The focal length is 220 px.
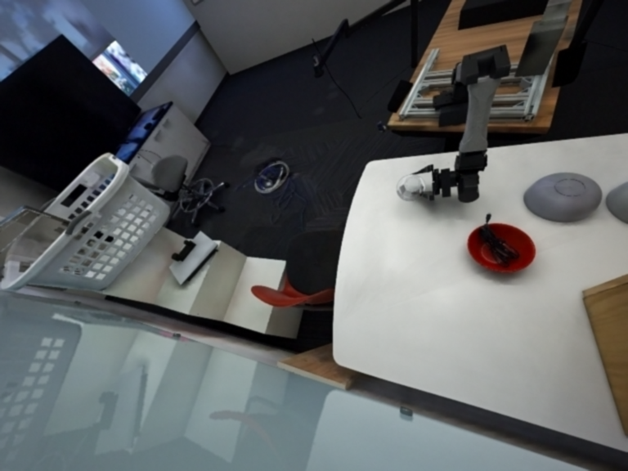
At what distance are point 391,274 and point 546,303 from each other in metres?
0.411

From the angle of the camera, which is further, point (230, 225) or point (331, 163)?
point (230, 225)

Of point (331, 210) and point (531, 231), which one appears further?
point (331, 210)

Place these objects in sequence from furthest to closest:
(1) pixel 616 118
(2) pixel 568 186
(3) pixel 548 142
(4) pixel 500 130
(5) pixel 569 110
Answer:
(5) pixel 569 110 → (1) pixel 616 118 → (4) pixel 500 130 → (3) pixel 548 142 → (2) pixel 568 186

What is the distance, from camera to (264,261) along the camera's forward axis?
1.451 metres

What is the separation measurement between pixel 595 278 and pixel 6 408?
43.29 inches

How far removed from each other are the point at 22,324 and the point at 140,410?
1.643 ft

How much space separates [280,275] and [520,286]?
109.2 cm

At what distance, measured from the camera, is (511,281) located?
2.131 ft

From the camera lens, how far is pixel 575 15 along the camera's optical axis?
0.967 m

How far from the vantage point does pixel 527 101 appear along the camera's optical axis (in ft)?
2.690

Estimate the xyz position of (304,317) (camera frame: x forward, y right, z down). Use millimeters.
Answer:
(1575, -68, 598)

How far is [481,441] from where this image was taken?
0.389m

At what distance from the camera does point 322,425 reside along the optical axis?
0.298m

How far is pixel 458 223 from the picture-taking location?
0.783 m

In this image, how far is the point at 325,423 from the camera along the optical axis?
1.013 ft

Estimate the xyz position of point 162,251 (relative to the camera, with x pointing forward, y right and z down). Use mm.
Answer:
(1337, -937, 98)
